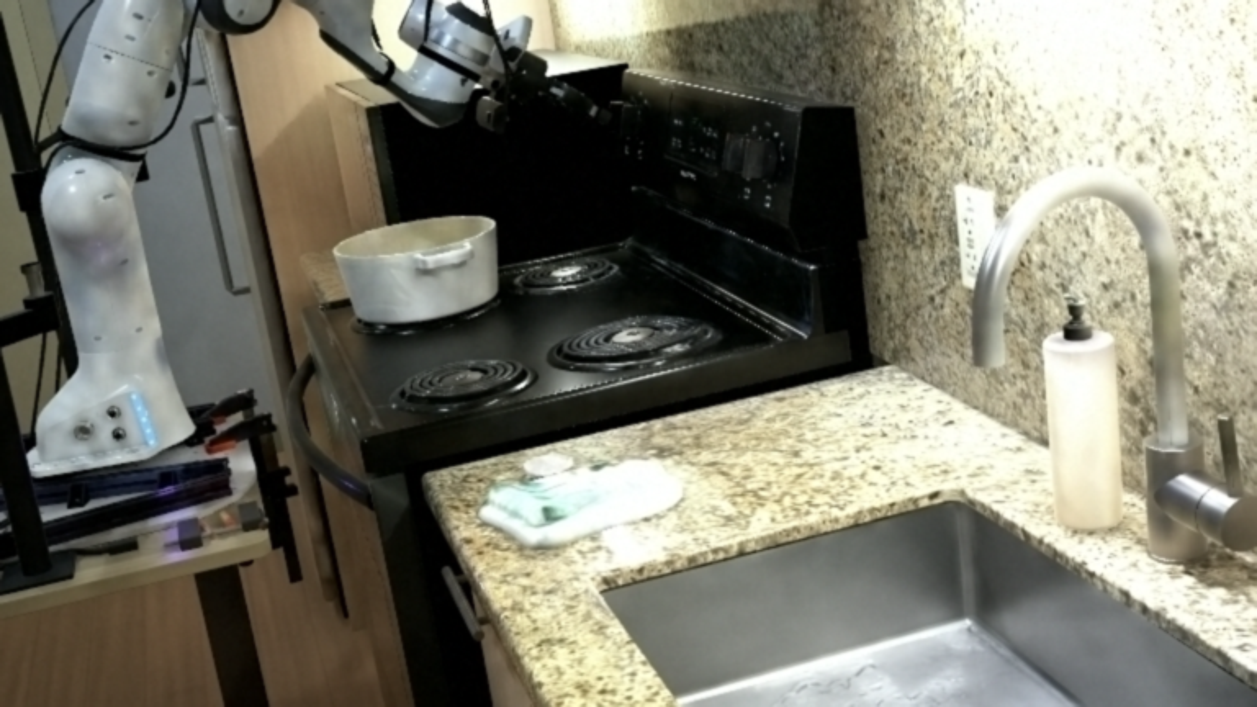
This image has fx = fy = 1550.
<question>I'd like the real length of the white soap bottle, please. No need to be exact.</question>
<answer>It's about 0.2m long.</answer>
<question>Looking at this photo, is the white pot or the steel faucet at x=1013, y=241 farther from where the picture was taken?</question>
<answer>It's the white pot.</answer>
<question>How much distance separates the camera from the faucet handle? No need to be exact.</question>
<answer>It's 1.2m away.</answer>
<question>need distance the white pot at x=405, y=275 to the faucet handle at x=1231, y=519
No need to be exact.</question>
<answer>It's about 1.3m.</answer>
